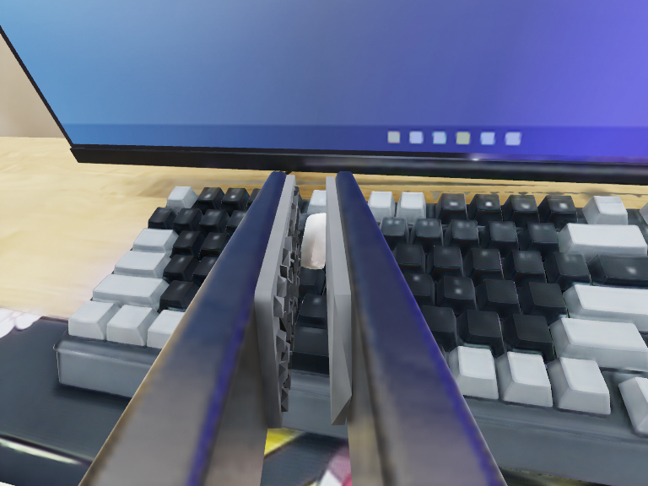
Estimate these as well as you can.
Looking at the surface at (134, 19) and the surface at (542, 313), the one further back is the surface at (134, 19).
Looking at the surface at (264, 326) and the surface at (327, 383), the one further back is the surface at (327, 383).
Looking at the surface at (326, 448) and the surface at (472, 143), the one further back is the surface at (472, 143).
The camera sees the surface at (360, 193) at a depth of 71 mm.
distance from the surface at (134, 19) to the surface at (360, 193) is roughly 208 mm
